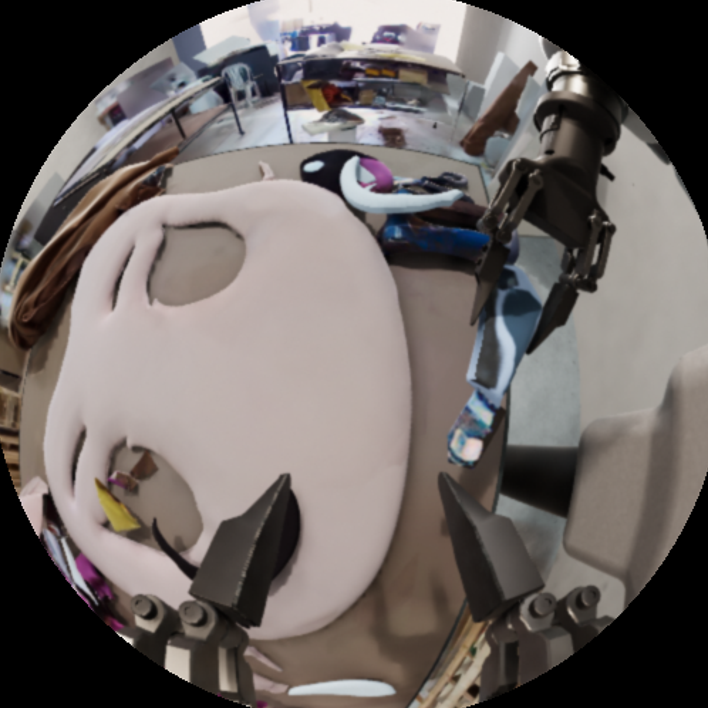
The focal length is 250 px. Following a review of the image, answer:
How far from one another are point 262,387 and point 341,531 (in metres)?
0.18

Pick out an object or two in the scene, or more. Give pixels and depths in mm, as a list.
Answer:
- brown offcut (137, 472): 251 mm
- large pink sheet (322, 313): 287 mm
- brown folded cloth (128, 194): 364 mm
- yellow triangle scrap (114, 503): 206 mm

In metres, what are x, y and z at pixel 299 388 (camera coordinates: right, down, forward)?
(-0.059, 0.037, 0.267)

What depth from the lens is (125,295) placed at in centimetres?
31.3

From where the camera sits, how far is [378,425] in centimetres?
25.6

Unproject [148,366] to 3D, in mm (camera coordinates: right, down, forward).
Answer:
(-291, 17, 278)

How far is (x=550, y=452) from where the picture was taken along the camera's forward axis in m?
0.33

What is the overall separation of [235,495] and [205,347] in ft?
0.60

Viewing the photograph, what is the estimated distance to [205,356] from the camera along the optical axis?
27.8 centimetres

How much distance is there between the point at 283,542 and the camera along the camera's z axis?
0.689 feet

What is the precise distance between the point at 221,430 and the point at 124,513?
23.1 cm

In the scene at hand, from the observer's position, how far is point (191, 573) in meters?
0.17

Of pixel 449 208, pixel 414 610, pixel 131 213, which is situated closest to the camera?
pixel 414 610

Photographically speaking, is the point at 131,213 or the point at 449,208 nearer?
the point at 449,208

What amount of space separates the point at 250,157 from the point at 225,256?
0.32 metres

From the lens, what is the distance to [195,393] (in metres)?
0.27

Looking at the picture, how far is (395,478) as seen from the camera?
0.24 metres

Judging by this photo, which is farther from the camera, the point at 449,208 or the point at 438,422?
the point at 449,208
